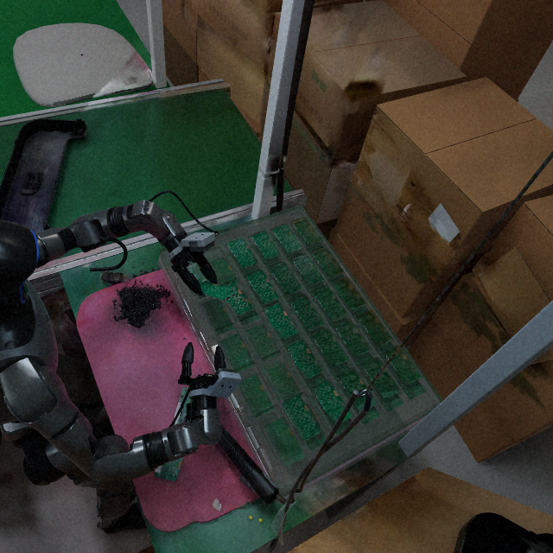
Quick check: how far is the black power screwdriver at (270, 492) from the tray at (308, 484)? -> 4.3 inches
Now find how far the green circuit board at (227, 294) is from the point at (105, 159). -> 30.5 inches
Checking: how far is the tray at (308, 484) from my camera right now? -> 40.0 inches
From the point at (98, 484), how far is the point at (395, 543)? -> 28.5 inches
